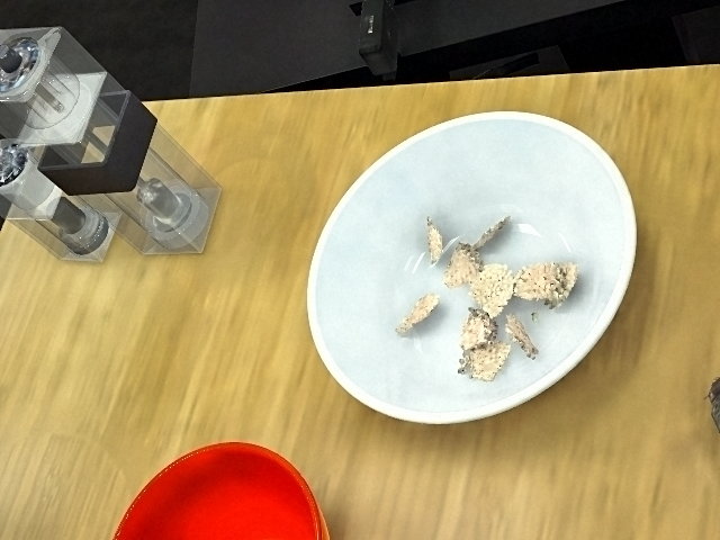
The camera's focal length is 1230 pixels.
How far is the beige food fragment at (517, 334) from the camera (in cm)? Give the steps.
Actual size ≈ 2.4 cm
Edges: (506, 316), (533, 359)
Size in pixels = √((533 − 506)² + (359 − 316)²) = 51 px
Depth = focal length × actual size ÷ size in pixels = 1230 × 2.4 ÷ 51 = 57.9 cm
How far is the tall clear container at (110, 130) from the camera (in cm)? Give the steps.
Actual size ≈ 6.2 cm
Edges: (57, 185), (139, 101)
Size in pixels = √((139 − 57)² + (185 − 101)²) = 117 px
Depth = focal length × actual size ÷ size in pixels = 1230 × 6.2 ÷ 117 = 65.2 cm
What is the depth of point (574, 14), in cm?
75.1
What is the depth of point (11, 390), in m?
0.711
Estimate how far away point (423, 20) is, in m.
0.799
